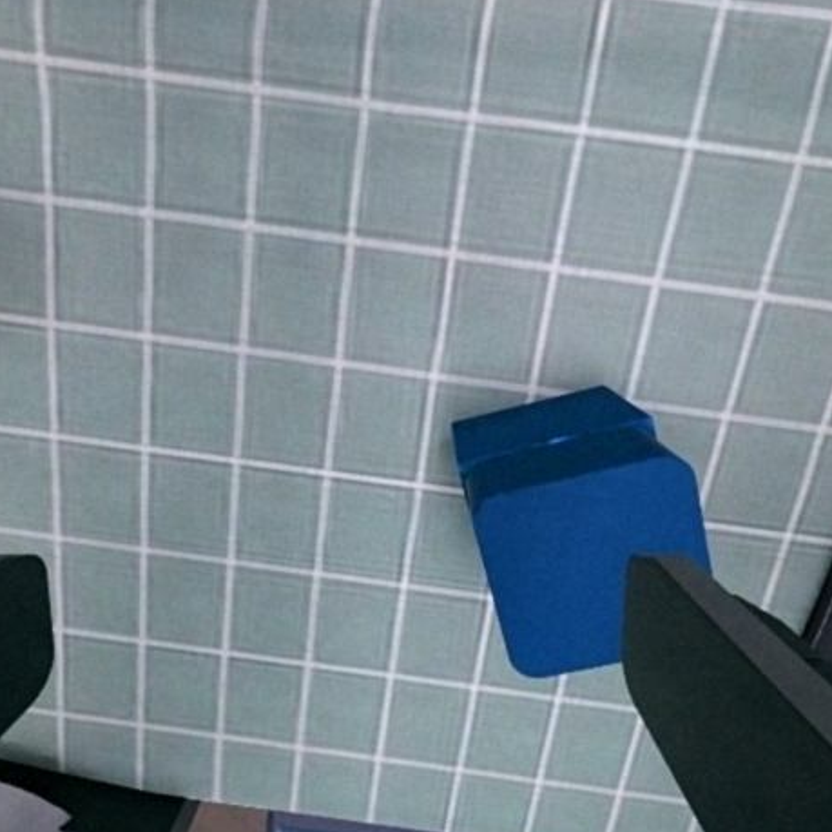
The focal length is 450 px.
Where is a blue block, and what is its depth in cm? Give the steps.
Pixel: (542, 533)
Endpoints: (480, 556), (699, 501)
Apparent size = √((699 - 480)² + (556 - 501)²) = 226 px
Physical size ≈ 6.0 cm
Distance from the camera = focal length × physical size / apparent size = 450 × 6.0 / 226 = 11.9 cm
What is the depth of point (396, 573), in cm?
19.7
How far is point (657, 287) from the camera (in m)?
0.17
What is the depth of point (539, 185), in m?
0.16
